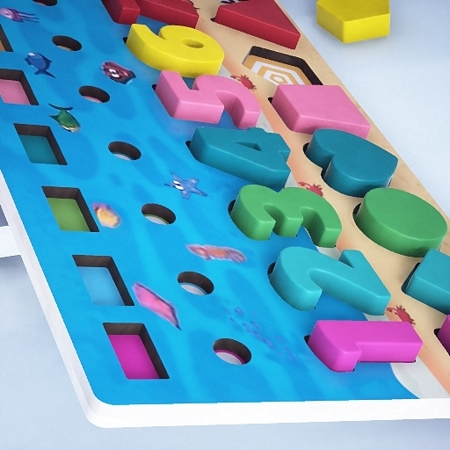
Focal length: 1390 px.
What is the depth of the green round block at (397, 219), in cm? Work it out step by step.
Actual size ≈ 3.2 cm
Endpoints: (362, 202), (442, 242)
Apparent size = √((442 − 362)² + (242 − 202)²) = 89 px
Distance from the camera = focal length × actual size ÷ apparent size = 1390 × 3.2 ÷ 89 = 50.0 cm
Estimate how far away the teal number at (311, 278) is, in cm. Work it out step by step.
Actual size ≈ 3.8 cm
Endpoints: (270, 276), (383, 283)
Apparent size = √((383 − 270)² + (283 − 276)²) = 113 px
Distance from the camera = focal length × actual size ÷ apparent size = 1390 × 3.8 ÷ 113 = 46.7 cm
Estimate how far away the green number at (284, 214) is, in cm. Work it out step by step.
Actual size ≈ 3.9 cm
Endpoints: (232, 209), (340, 220)
Apparent size = √((340 − 232)² + (220 − 209)²) = 109 px
Distance from the camera = focal length × actual size ÷ apparent size = 1390 × 3.9 ÷ 109 = 49.7 cm
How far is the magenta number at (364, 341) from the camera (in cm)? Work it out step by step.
Actual size ≈ 1.4 cm
Endpoints: (364, 362), (365, 320)
Apparent size = √((365 − 364)² + (362 − 320)²) = 42 px
Distance from the camera = focal length × actual size ÷ apparent size = 1390 × 1.4 ÷ 42 = 46.3 cm
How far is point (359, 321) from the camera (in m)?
0.441
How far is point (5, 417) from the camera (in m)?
0.478
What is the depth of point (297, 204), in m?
0.490
